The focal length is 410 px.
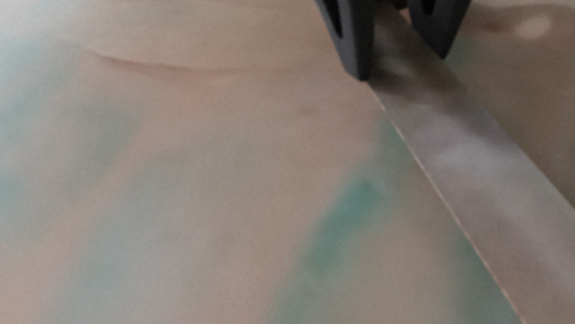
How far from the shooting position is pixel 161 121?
0.216m

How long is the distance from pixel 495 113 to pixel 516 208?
8.7 cm

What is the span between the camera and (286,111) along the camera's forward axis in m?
0.204

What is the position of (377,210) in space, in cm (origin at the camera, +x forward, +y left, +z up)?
(16.3, -3.5, -1.9)

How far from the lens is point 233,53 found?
240mm

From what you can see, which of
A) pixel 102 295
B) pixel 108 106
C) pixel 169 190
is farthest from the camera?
pixel 108 106

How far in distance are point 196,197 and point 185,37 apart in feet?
0.409

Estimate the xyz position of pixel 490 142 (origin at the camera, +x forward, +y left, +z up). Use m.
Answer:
(0.120, -0.059, 0.006)

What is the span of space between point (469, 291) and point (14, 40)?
330 mm

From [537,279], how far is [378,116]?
4.24 inches

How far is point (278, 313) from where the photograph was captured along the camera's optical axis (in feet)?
0.477

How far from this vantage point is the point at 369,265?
0.493 ft

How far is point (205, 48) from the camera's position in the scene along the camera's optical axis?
24.8cm

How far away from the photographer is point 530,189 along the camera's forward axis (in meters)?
0.110

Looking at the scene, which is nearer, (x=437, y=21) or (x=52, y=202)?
(x=437, y=21)

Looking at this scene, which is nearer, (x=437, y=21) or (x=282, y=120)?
(x=437, y=21)

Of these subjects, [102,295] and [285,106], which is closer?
[102,295]

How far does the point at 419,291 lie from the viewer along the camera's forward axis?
0.142m

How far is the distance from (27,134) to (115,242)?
102 millimetres

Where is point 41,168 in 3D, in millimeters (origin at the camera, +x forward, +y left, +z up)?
(210, 126, -3)

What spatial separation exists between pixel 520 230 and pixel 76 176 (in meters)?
0.190

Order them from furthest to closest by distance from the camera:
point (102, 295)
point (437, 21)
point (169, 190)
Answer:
point (169, 190) > point (102, 295) > point (437, 21)

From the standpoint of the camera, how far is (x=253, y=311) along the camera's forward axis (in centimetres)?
14.8
